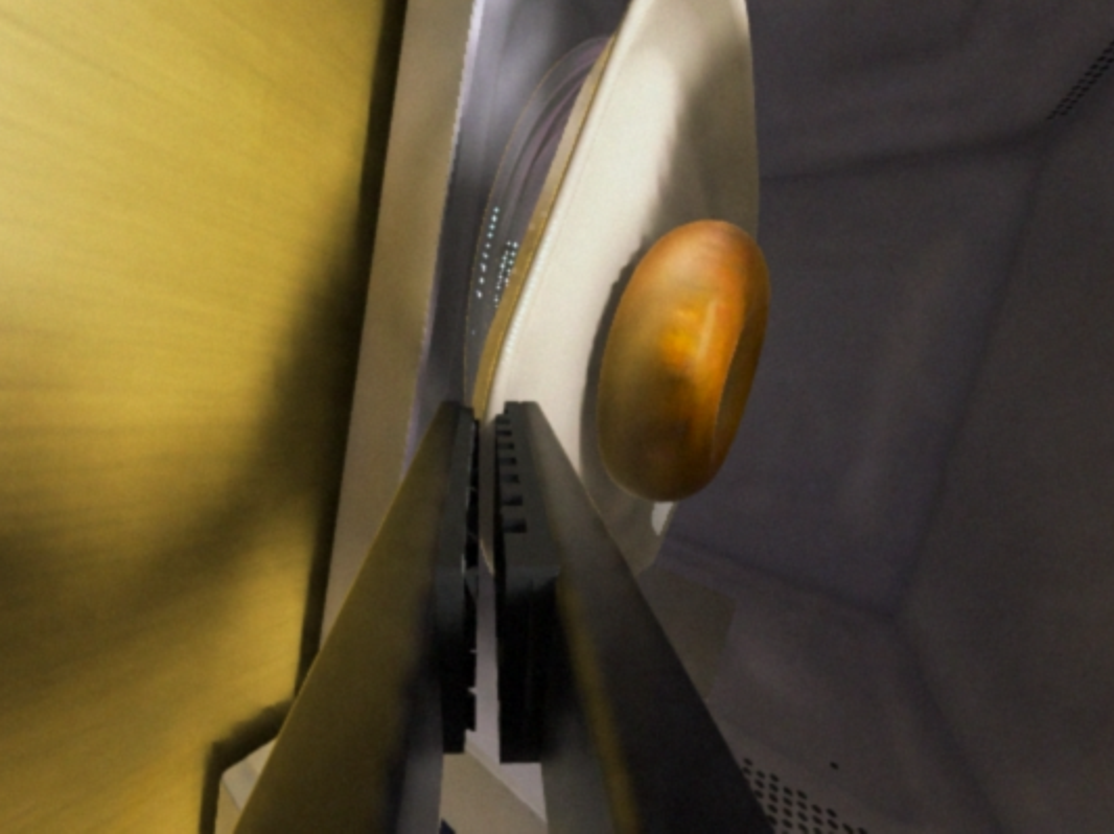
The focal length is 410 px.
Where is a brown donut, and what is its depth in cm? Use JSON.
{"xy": [667, 429], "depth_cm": 9.5}
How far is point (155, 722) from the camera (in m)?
0.13
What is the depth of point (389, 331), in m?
0.14
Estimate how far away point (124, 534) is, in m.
0.12
